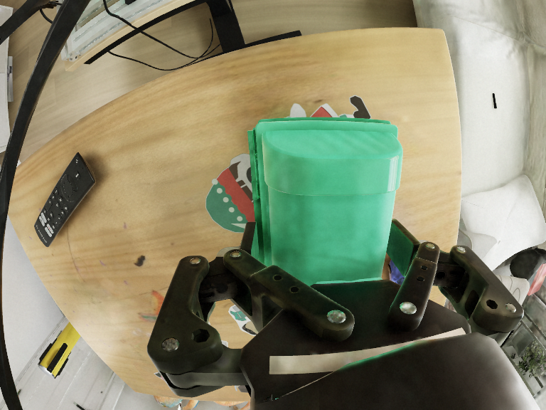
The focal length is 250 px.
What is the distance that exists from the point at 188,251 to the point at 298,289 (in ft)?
0.586

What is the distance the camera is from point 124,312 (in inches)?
10.78

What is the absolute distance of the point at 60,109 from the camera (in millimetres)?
1024

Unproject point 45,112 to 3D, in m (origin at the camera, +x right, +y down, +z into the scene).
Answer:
(-1.454, -0.589, 1.021)

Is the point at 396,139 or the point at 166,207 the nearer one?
the point at 396,139

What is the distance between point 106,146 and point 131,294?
181 millimetres

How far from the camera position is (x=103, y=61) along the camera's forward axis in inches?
37.15

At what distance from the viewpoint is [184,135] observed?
0.627 feet

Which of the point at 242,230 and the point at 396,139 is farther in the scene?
the point at 242,230

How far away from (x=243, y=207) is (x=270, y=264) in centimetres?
7.8

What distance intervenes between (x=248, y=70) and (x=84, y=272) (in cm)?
31.3

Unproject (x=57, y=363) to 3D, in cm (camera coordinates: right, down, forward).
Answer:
(-63.2, 46.5, 41.7)

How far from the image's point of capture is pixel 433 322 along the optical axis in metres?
0.066

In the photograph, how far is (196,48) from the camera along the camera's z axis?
0.950 meters

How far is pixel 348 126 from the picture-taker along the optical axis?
0.118 m

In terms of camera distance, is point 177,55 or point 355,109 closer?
point 355,109

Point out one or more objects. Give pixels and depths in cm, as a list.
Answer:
- black remote control [67, 191]: 19.3 cm
- white pillow [517, 218]: 70.0 cm

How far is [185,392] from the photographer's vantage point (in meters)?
0.064
